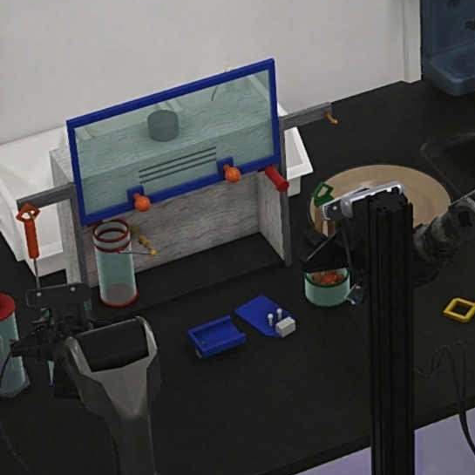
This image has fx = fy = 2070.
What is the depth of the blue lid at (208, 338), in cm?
317.1
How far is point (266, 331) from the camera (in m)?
3.019
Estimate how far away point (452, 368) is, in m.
2.735
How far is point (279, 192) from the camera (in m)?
3.065
